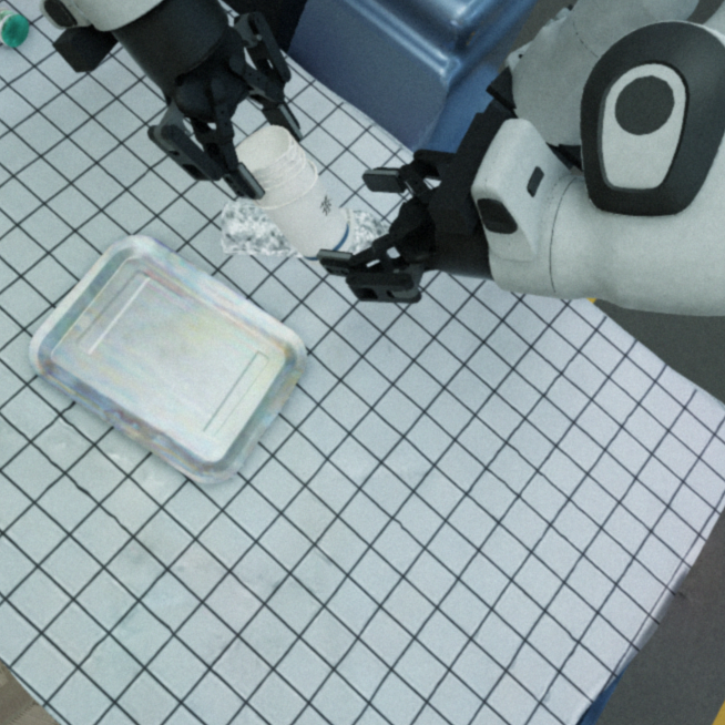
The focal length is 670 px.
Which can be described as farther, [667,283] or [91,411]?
[91,411]

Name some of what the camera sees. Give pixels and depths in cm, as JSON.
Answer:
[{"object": "colourful feather shuttlecock", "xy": [6, 23], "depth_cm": 74.7}, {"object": "silver metal tray", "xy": [135, 348], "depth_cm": 71.5}]

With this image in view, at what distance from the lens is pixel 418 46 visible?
3.116ft

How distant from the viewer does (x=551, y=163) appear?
0.462 meters

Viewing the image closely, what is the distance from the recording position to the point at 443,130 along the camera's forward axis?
115.5 centimetres

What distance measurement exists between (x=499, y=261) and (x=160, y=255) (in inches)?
16.47

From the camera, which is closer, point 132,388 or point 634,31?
point 634,31

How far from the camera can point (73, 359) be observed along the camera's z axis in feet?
2.293

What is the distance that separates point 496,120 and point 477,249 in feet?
0.298

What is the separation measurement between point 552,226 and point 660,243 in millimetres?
68

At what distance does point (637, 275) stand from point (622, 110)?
0.330 feet

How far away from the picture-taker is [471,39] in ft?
3.071

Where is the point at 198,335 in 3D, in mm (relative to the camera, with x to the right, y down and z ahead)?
(-179, -30, 732)

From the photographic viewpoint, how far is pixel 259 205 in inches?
23.27

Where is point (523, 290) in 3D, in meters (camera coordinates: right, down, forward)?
(0.118, -0.053, 0.494)

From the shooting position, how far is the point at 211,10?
0.458m

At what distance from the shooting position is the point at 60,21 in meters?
0.478
